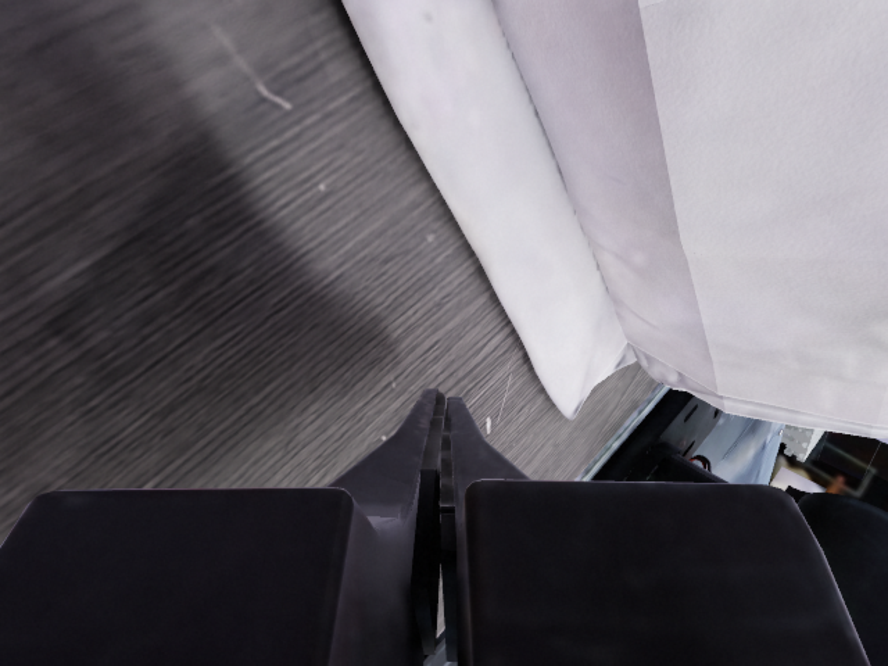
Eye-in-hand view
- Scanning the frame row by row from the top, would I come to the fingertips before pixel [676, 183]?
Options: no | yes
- no
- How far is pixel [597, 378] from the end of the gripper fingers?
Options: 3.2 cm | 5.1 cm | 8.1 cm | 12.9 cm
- 12.9 cm
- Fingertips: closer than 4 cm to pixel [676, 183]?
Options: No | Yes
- No
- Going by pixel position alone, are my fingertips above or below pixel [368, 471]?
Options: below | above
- above
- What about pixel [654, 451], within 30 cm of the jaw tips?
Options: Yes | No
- Yes
